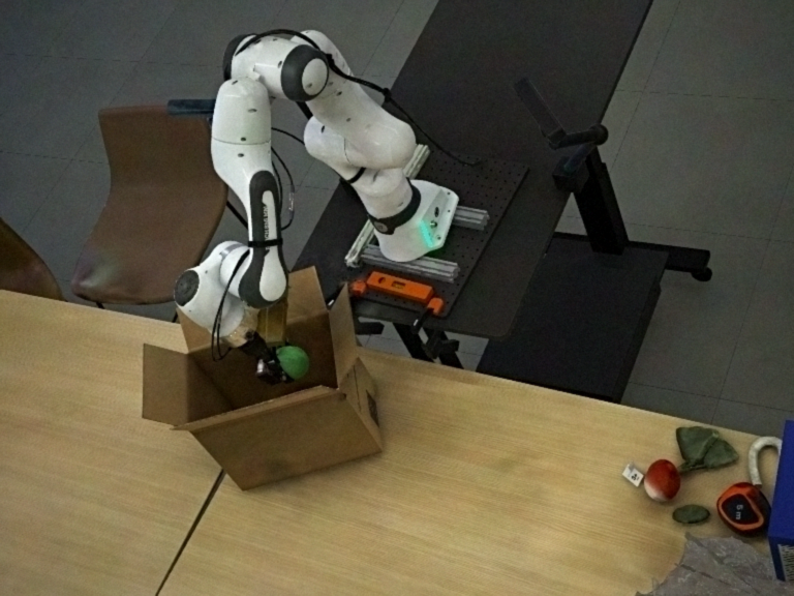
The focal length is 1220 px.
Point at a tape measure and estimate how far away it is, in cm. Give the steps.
Pixel: (746, 518)
Endpoints: (729, 528), (763, 494)
Apparent size = √((763 - 729)² + (528 - 494)²) = 48 px
Actual size ≈ 8.9 cm
Distance = focal length × actual size / apparent size = 1220 × 8.9 / 48 = 226.2 cm
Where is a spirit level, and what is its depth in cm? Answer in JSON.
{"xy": [415, 294], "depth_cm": 273.0}
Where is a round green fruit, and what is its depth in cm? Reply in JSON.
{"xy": [293, 356], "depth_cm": 251.6}
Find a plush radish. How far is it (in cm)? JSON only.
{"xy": [658, 478], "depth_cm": 231.9}
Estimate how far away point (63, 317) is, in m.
3.250
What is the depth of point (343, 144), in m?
2.533
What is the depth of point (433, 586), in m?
2.417
